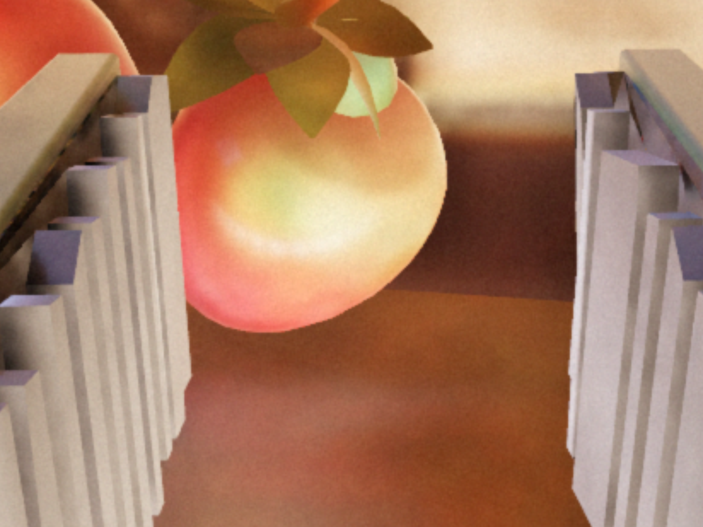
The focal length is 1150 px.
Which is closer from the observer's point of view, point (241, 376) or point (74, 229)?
point (74, 229)

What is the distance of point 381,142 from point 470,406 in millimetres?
30

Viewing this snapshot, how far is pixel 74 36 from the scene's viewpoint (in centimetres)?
8.5

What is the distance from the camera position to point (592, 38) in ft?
0.312

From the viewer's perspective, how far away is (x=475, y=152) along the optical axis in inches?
4.11

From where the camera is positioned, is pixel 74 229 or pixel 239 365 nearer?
pixel 74 229

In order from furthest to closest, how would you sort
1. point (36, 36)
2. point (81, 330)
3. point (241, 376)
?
point (241, 376) > point (36, 36) > point (81, 330)

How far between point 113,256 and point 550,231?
6.2 centimetres

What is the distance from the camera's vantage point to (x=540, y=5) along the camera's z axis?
93 mm

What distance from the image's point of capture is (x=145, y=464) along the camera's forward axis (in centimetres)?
6.6

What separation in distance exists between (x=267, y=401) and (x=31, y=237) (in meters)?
0.056

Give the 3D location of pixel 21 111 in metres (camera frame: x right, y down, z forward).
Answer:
(-0.018, -0.008, 0.065)

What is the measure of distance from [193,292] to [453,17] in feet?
0.102

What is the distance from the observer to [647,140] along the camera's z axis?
6.2 centimetres

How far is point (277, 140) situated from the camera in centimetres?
8.2

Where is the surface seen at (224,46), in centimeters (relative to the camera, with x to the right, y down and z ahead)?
(-0.9, -1.5, 8.2)

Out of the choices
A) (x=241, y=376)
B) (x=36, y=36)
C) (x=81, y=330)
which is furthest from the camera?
(x=241, y=376)

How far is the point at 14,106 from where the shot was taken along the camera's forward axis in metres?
0.065

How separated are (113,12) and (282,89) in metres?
0.023

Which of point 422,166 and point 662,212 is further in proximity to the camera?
point 422,166

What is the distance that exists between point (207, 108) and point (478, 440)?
0.126ft

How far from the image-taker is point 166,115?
74mm

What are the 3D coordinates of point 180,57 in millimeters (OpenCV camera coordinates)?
(-12, -15, 81)
